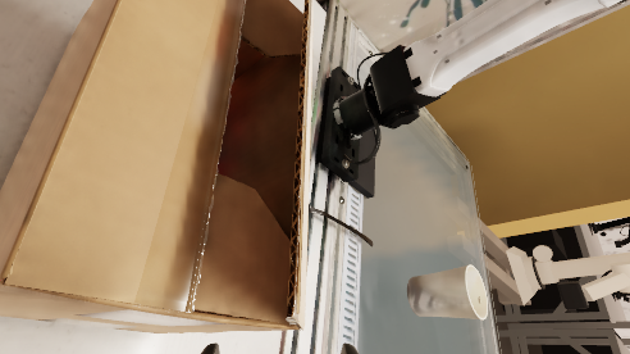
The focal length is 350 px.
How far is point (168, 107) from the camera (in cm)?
16.3
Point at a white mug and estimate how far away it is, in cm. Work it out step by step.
Pixel: (442, 293)
Opposite edges: (407, 291), (485, 291)
Size in the image = 485 - 407 = 78 px
Real size: about 12.2 cm
Depth = focal length * real size / size in the image = 350 * 12.2 / 78 = 54.7 cm
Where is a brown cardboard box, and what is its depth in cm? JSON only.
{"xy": [145, 214], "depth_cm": 14.0}
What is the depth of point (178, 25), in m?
0.181
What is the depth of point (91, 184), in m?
0.128
